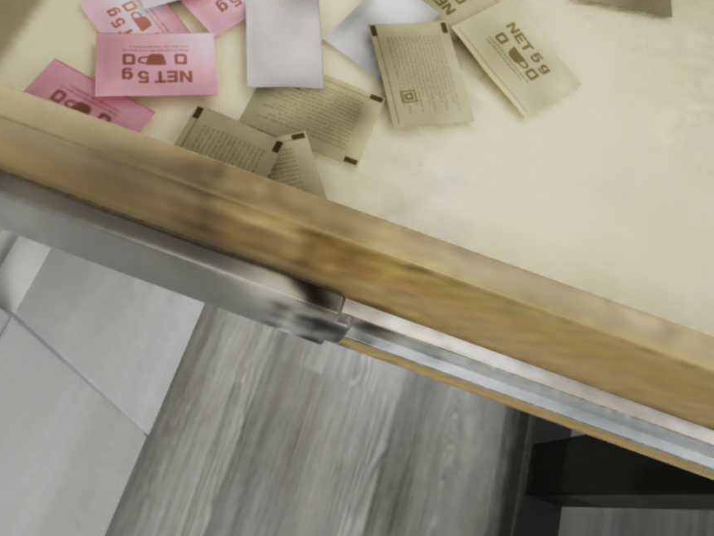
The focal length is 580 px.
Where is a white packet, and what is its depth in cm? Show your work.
Position in the image: (278, 50)
Edge pixels: (246, 41), (321, 40)
Span in pixels = sqrt((321 - 246)^2 + (41 - 40)^2) = 75 px
Physical span ≈ 3.9 cm
Depth = focal length * physical span / span in pixels = 580 * 3.9 / 75 = 30.2 cm
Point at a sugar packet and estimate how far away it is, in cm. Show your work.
Position in the image: (529, 81)
Edge pixels: (481, 11), (552, 102)
Span in pixels = sqrt((552 - 481)^2 + (102 - 11)^2) = 115 px
Physical span ≈ 6.4 cm
Depth = focal length * physical span / span in pixels = 580 * 6.4 / 115 = 32.3 cm
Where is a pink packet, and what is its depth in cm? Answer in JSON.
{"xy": [110, 11], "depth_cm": 29.7}
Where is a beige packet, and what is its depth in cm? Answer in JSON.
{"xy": [427, 82], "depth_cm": 30.0}
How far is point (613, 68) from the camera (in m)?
0.325
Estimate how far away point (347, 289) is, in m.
0.211
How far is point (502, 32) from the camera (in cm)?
31.6
